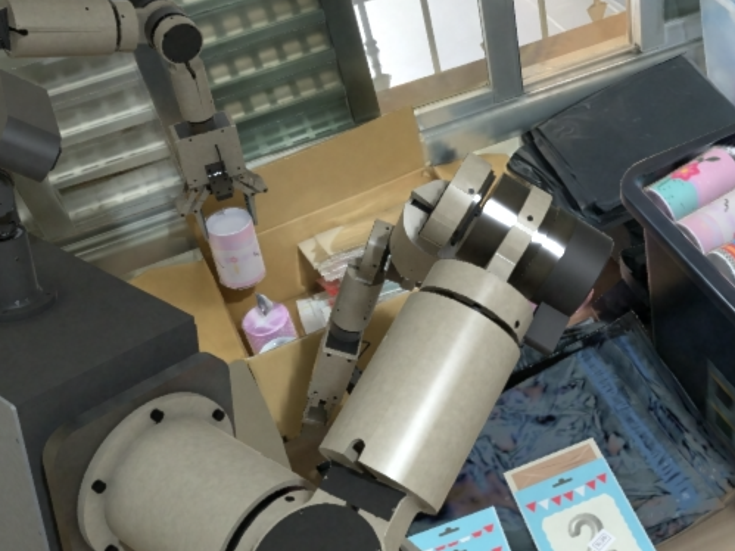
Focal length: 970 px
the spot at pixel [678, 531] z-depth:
113 cm
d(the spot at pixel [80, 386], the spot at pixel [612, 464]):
68 cm
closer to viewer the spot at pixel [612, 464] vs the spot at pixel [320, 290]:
the spot at pixel [612, 464]
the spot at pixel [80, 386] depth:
83 cm
